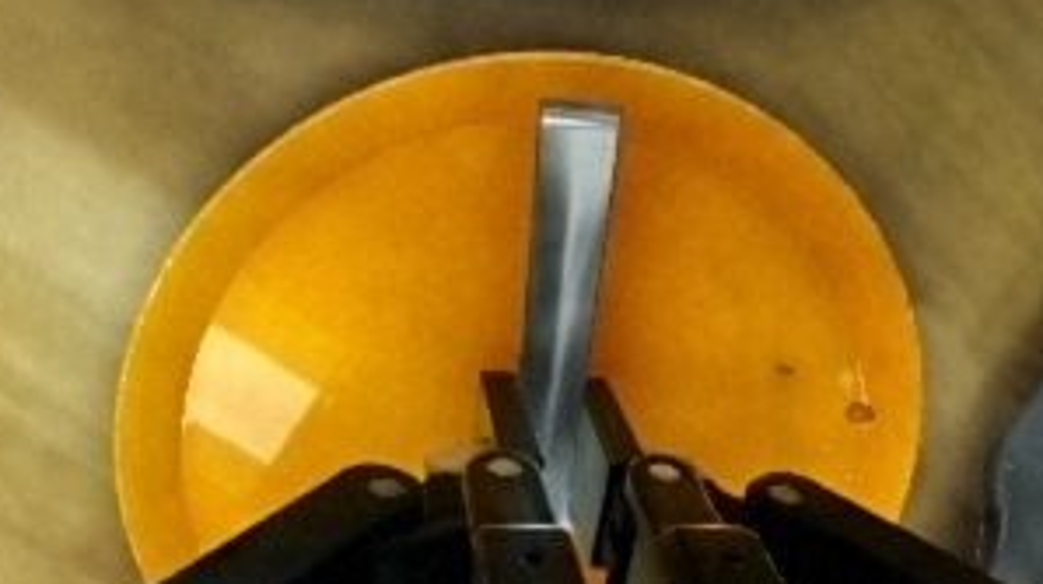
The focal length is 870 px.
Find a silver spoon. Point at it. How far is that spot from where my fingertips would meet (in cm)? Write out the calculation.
Where the fingertips would meet: pixel (536, 419), depth ~ 17.4 cm
Silver spoon: pixel (575, 138), depth ~ 13.5 cm
Ahead = object depth - fingertip depth = 13.5 - 17.4 = -3.9 cm
Right of the fingertips ~ 0.1 cm
Down from the fingertips ~ -4.7 cm
Total distance = sqrt(ahead**2 + right**2 + down**2) = sqrt((-3.9)**2 + 0.1**2 + (-4.7)**2) = 6.1 cm
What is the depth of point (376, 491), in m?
0.121
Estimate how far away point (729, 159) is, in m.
0.154
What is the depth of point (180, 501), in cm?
18.5
